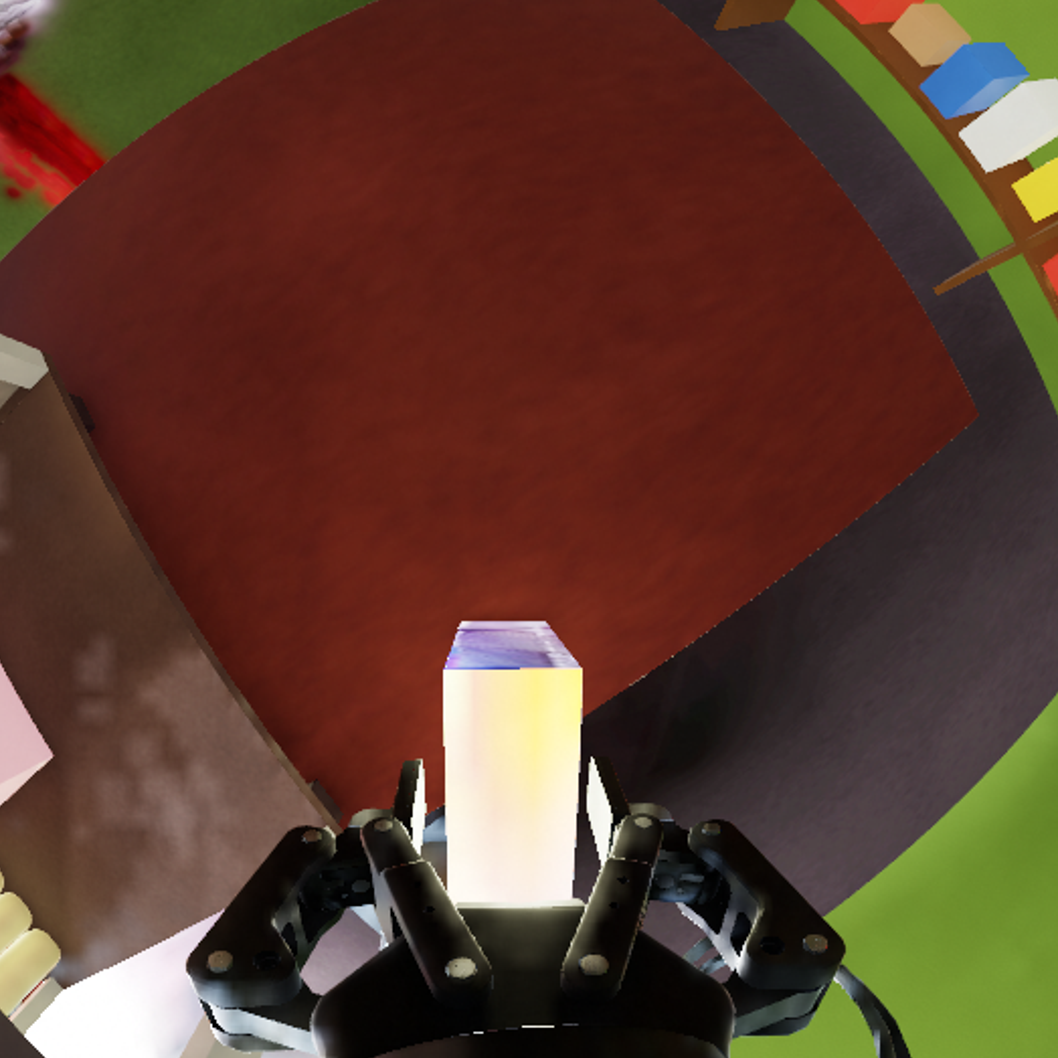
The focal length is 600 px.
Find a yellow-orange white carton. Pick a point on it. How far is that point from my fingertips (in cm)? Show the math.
Where the fingertips would meet: pixel (506, 777), depth ≈ 20.1 cm
Yellow-orange white carton: pixel (531, 747), depth ≈ 18.5 cm
Forward = object depth - fingertip depth = 18.5 - 20.1 = -1.6 cm
Right of the fingertips ≈ 0.7 cm
Down from the fingertips ≈ -1.4 cm
Distance = sqrt(forward^2 + right^2 + down^2) = sqrt((-1.6)^2 + 0.7^2 + (-1.4)^2) = 2.2 cm
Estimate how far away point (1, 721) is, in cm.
23.9
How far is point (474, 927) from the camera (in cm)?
11.8
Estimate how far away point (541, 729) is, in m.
0.184
